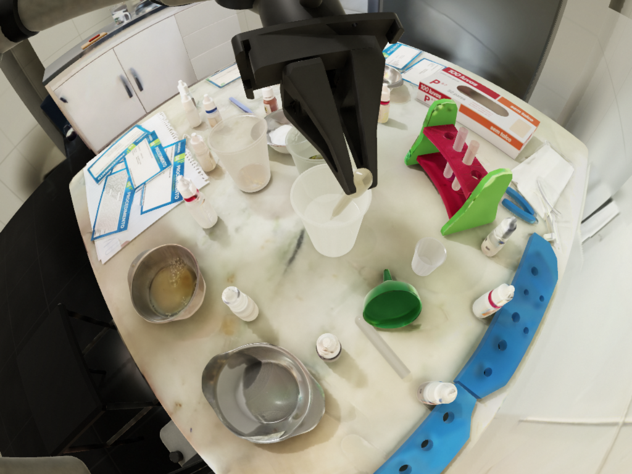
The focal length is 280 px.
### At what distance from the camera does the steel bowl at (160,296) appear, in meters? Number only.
0.288

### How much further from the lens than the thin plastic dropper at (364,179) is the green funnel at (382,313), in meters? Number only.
0.118

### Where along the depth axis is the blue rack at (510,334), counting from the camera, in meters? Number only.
0.231

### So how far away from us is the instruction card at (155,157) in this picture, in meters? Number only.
0.409

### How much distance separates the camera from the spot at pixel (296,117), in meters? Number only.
0.176

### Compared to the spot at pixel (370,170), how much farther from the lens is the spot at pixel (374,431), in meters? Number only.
0.060

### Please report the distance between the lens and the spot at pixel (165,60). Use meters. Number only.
1.283

